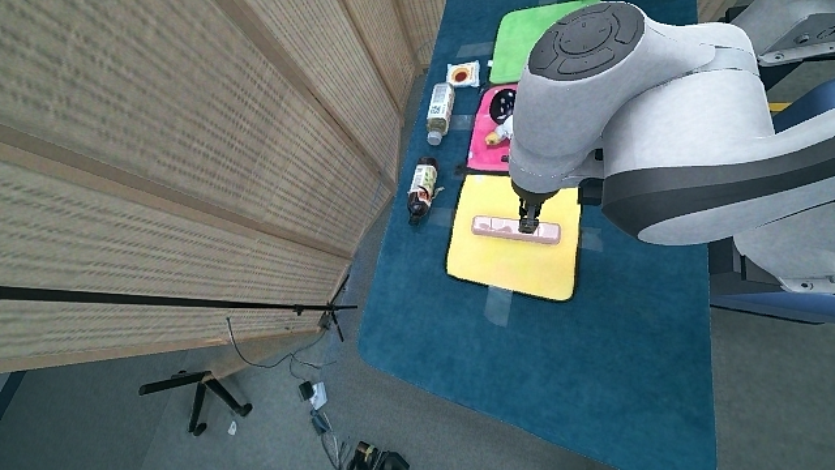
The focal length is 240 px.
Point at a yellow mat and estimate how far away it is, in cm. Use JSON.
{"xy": [549, 263], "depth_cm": 55.1}
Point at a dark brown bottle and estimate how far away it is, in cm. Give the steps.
Pixel: (428, 174)
Edge pixels: (416, 217), (435, 160)
Apparent size = √((435 - 416)² + (217 - 160)²) = 60 px
Real size ≈ 16.9 cm
Depth = focal length × real size / apparent size = 240 × 16.9 / 60 = 67.6 cm
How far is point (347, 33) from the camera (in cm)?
109.5
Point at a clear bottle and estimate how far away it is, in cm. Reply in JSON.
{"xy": [441, 102], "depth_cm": 70.3}
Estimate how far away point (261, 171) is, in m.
0.848
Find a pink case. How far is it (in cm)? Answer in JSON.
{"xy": [549, 234], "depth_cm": 54.3}
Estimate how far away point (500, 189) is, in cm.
63.5
